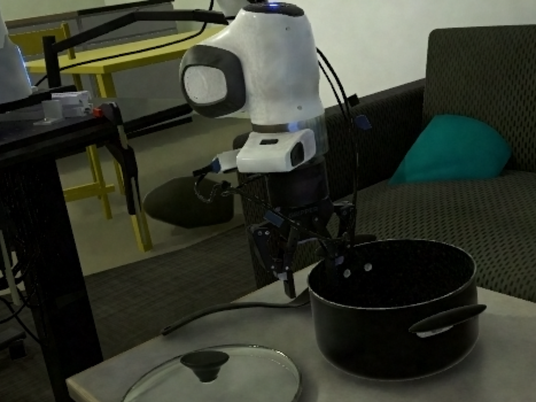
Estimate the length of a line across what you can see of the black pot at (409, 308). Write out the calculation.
True size ≈ 21.7 cm
Edges: (311, 300), (479, 317)
Size in pixels = sqrt((479 - 311)^2 + (317 - 300)^2) = 169 px
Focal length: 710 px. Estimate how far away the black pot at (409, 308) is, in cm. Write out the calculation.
Depth = focal length * true size / size in pixels = 710 * 21.7 / 169 = 91.2 cm
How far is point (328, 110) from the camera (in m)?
1.76
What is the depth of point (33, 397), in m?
1.84
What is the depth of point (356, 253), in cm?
105.2
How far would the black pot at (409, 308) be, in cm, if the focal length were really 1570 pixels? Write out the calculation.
Depth = focal length * true size / size in pixels = 1570 * 21.7 / 169 = 201.6 cm
